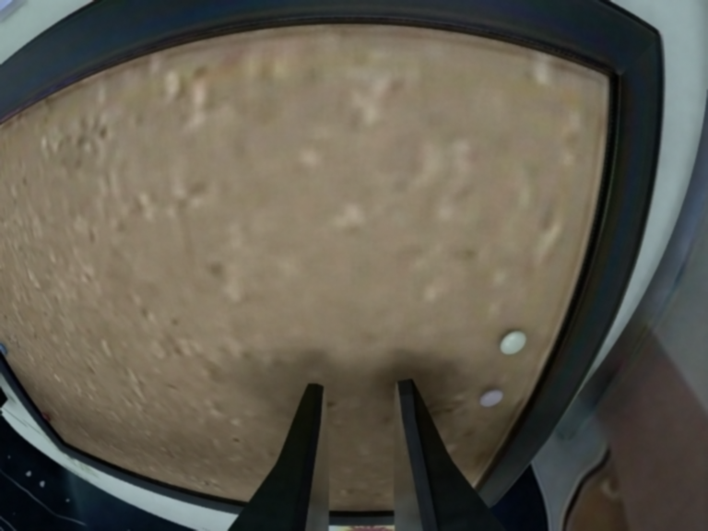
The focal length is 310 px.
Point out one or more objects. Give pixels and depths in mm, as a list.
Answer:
- white thumbtack (507, 344): 94 mm

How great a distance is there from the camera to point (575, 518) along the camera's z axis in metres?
0.092

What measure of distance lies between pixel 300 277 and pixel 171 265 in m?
0.042

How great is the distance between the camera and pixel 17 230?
8.0cm

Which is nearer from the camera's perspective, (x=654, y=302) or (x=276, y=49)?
(x=276, y=49)

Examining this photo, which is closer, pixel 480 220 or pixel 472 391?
pixel 480 220

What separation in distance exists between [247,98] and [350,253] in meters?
0.049

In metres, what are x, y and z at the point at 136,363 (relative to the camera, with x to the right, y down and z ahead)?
(-0.093, 0.042, 0.107)

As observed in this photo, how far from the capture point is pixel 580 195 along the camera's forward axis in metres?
0.075

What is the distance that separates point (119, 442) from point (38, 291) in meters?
0.118

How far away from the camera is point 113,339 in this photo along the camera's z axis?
10.2 cm

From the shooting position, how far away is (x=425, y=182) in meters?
0.076

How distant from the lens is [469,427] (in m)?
0.120

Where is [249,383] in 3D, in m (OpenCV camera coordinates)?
(-0.039, 0.045, 0.107)

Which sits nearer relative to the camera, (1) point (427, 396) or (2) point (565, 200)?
(2) point (565, 200)

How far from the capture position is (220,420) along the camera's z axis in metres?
0.120

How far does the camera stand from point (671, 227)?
8.9 centimetres

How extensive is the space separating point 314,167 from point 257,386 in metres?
0.082
